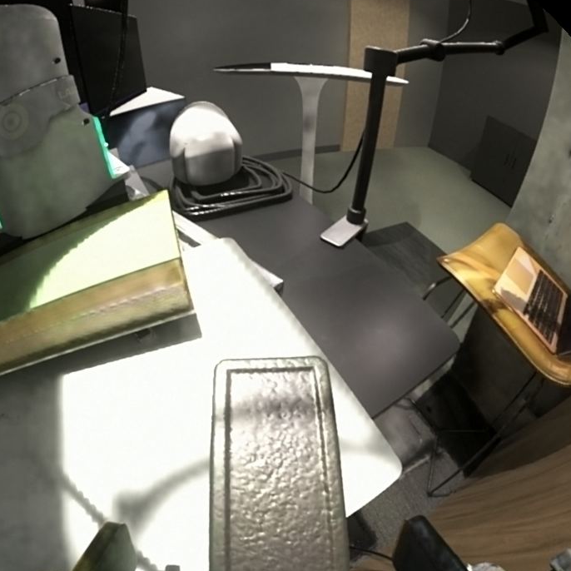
**Question:** how far is it the yellow chair seen at column 485, row 269 to the point at column 188, row 528
Use cm. Answer in JSON.
**Answer:** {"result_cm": 79.1}

**Question:** What is the depth value of the grey rectangular block seen at column 270, row 449, in cm? Answer in JSON.
**Answer:** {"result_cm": 9.8}

**Question:** Distance of the point at column 256, row 478 from the lens, in cm? Answer in JSON.
**Answer:** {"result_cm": 9.0}

**Question:** Need the farther of the green book seen at column 88, row 281 and the cable coil seen at column 253, row 204 from the camera. Answer in JSON.
**Answer:** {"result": "cable coil"}

**Question:** Which is the more distant of the white rounded block seen at column 206, row 160 and the yellow chair seen at column 485, row 269? Answer in JSON.
**Answer:** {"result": "yellow chair"}

